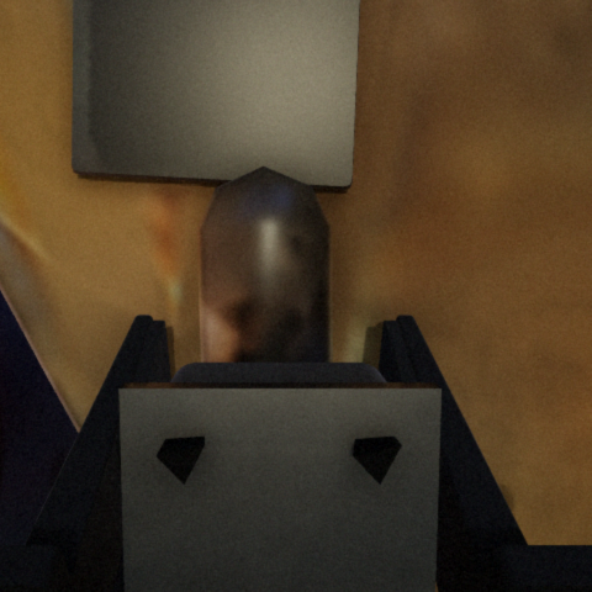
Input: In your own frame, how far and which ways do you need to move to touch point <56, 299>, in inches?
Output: left 2.3, up 0.2 and forward 0.7
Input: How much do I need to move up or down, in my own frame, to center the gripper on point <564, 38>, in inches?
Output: up 2.6
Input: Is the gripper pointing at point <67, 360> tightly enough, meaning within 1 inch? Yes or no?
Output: no
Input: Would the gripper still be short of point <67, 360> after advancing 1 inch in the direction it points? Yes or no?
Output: no
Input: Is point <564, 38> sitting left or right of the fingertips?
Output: right
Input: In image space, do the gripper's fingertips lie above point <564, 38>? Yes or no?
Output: no
